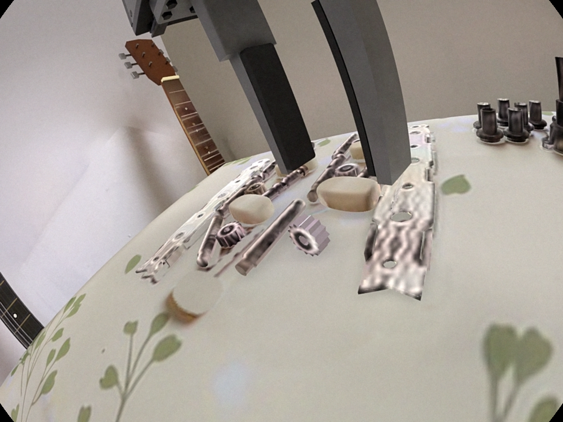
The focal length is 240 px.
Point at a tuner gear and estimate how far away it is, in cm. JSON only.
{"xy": [317, 235], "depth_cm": 5.6}
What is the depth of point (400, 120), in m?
0.049
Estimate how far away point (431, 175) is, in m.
0.065
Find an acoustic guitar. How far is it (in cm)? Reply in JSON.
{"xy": [152, 63], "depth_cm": 39.4}
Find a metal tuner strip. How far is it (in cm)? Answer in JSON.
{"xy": [397, 200], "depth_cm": 6.0}
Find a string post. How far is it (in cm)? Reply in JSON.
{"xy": [257, 256], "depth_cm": 6.4}
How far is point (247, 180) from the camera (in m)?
0.130
